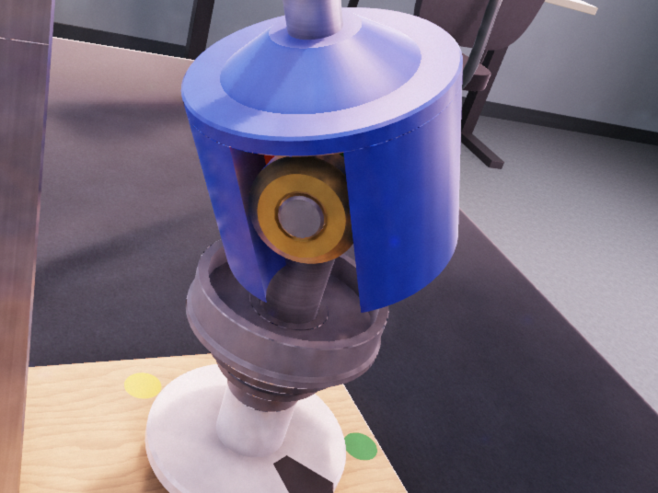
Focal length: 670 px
direct distance the spider near x=305, y=220–the tulip joint housing near x=240, y=84 (mm) = 31
the spider near x=305, y=220 distance from viewpoint (mm) = 141
point-to-point distance the surface at x=167, y=321–the surface at x=202, y=106 (mm) = 180
